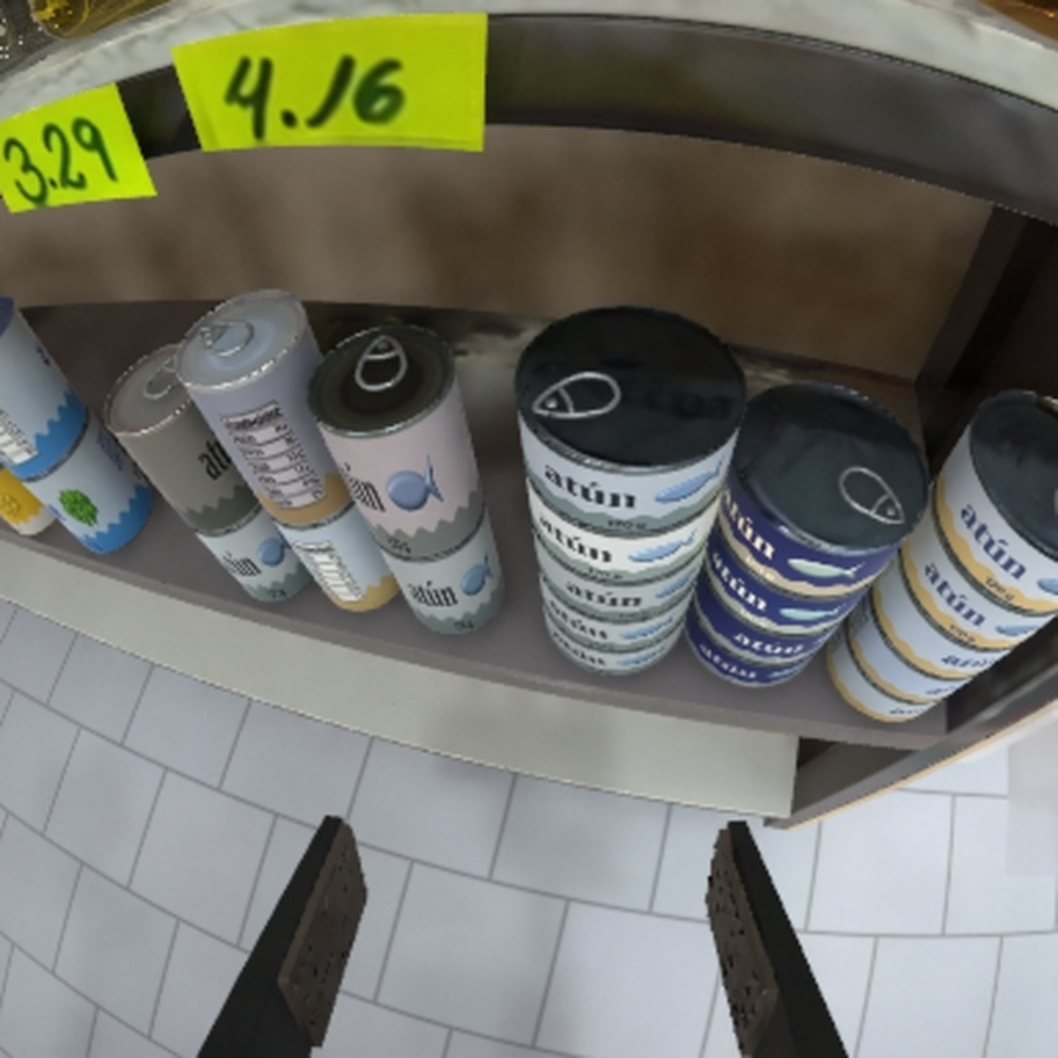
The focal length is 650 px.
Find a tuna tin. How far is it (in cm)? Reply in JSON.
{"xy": [618, 376], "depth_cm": 23.1}
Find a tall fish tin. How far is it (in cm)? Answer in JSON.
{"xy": [392, 417], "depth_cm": 23.4}
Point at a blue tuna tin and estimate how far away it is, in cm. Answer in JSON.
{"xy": [836, 447], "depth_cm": 25.3}
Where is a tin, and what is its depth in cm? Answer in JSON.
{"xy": [274, 354], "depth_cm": 23.4}
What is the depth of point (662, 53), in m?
0.09
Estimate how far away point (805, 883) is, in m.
0.69
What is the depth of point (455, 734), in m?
0.68
